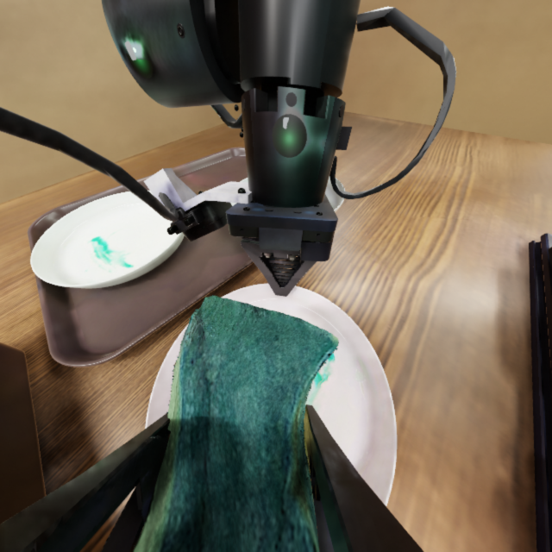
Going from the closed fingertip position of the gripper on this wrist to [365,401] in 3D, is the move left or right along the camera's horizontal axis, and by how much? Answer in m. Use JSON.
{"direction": "right", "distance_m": 0.087}

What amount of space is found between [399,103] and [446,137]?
183 mm

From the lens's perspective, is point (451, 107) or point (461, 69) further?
point (451, 107)

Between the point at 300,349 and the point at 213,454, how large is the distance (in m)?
0.045

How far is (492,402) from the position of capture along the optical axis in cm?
14.7

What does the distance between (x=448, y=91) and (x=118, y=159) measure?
1.910 feet

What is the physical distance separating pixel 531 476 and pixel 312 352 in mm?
211

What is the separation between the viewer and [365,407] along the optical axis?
0.455 ft

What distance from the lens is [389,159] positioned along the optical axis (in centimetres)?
40.0

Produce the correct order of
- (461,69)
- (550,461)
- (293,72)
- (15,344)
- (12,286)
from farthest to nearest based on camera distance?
1. (461,69)
2. (12,286)
3. (15,344)
4. (550,461)
5. (293,72)

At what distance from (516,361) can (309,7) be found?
0.998 ft

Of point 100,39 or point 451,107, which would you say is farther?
point 451,107

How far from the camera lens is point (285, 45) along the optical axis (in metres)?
0.072

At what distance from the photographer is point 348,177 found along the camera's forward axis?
0.355 m

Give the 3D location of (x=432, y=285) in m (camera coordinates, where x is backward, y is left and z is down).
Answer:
(-0.211, -0.194, 0.012)

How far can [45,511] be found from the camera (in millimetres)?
34

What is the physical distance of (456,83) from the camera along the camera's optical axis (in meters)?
0.453

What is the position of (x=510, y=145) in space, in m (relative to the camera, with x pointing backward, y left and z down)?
(-0.441, -0.607, -0.338)

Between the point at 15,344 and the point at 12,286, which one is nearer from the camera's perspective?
the point at 15,344

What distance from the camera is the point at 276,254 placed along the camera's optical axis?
13.7 cm

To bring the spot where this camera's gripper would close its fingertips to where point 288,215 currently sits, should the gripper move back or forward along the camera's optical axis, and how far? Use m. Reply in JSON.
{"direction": "forward", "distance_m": 0.021}

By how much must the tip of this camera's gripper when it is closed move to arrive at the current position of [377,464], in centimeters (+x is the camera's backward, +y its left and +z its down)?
(-3.9, -8.2, 6.3)

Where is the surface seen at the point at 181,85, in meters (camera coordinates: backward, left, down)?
(-0.103, 0.057, -0.115)

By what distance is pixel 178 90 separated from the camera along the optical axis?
10.7cm

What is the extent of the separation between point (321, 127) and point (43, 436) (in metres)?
0.297

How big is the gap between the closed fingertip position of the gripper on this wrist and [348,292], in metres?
0.170

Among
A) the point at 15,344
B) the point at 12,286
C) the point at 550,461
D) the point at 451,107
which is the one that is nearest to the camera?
the point at 550,461
